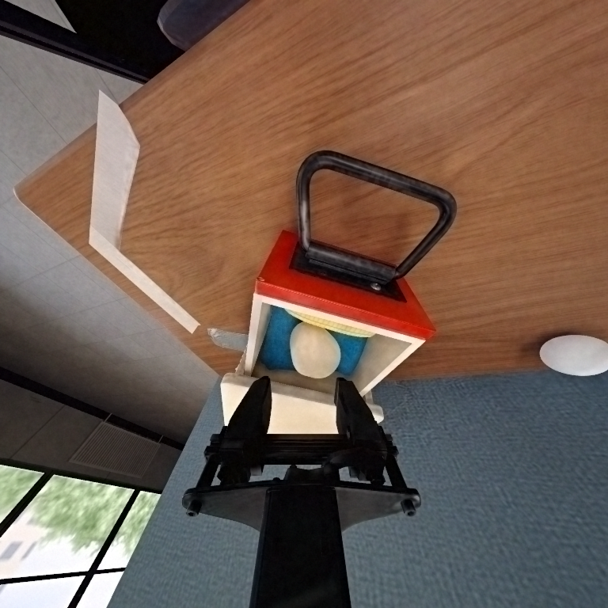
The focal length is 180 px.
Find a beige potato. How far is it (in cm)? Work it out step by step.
Position in the image: (312, 341)
Endpoints: (289, 343), (339, 360)
Size in the image = sqrt((339 - 289)^2 + (360 - 343)^2) = 53 px
Actual size ≈ 4.5 cm
Depth = focal length * actual size / size in the image = 180 * 4.5 / 53 = 15.3 cm
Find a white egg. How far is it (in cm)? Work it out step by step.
Position in the image: (586, 359)
Endpoints: (573, 335), (573, 375)
Size in the image = 375 - 335 = 40 px
Actual size ≈ 4.2 cm
Depth = focal length * actual size / size in the image = 180 * 4.2 / 40 = 18.9 cm
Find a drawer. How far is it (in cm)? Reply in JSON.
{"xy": [313, 288], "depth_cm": 11.1}
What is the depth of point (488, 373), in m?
0.27
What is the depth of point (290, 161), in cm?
13.5
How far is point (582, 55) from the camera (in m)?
0.10
